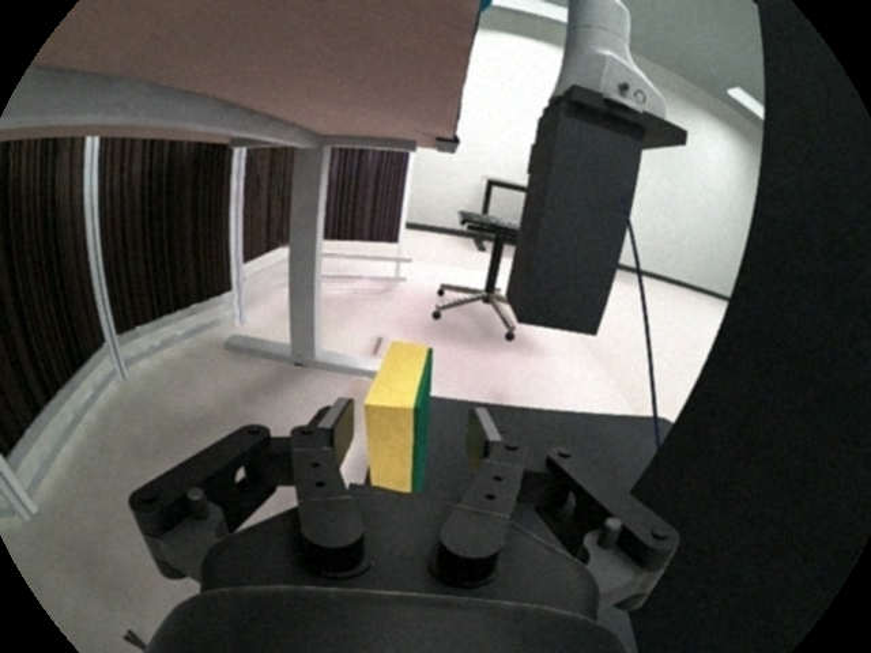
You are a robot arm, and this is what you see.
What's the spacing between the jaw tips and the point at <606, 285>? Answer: Around 44 centimeters
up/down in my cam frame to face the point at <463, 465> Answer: Down
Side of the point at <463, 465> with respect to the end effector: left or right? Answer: Right
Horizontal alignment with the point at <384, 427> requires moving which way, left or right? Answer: Left
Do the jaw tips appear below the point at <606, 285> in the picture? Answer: Yes
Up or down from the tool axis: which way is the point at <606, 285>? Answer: Up
